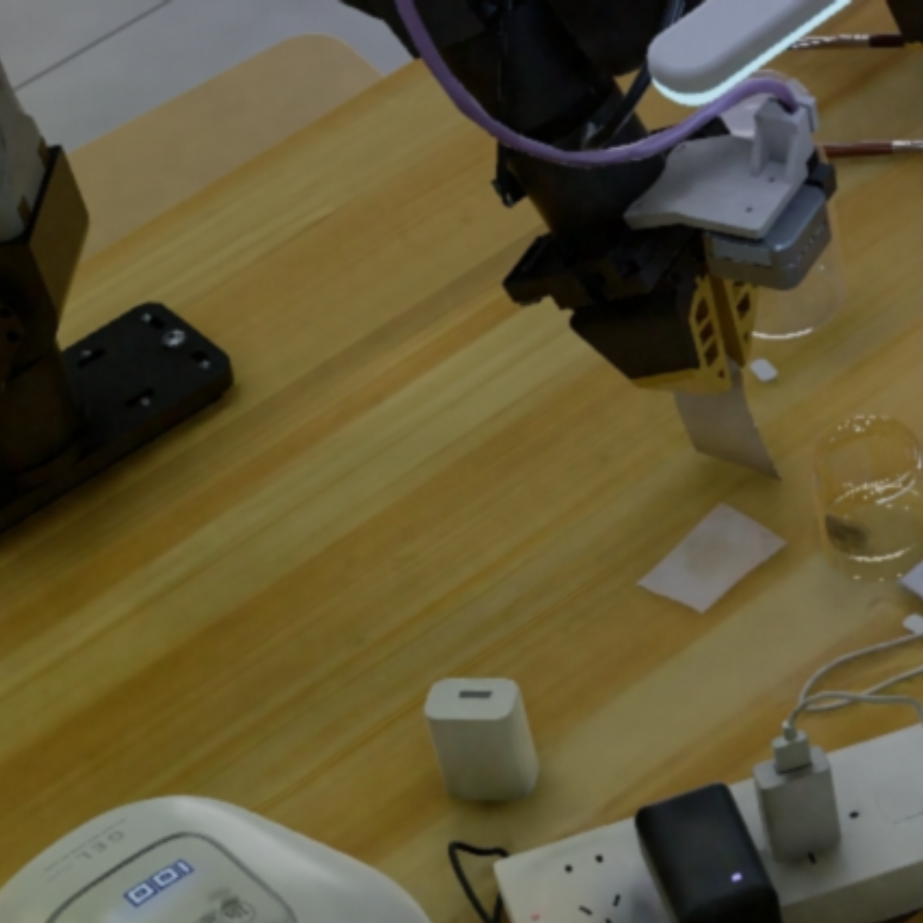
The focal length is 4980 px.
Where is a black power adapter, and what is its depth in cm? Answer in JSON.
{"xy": [683, 850], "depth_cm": 192.3}
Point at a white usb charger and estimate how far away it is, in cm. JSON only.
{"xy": [787, 817], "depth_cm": 194.4}
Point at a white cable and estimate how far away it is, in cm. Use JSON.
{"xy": [887, 700], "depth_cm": 190.5}
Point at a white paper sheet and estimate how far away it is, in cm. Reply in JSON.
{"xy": [729, 430], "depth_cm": 214.7}
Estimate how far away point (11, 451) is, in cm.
219.2
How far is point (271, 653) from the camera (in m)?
2.128
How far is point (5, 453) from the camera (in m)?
2.193
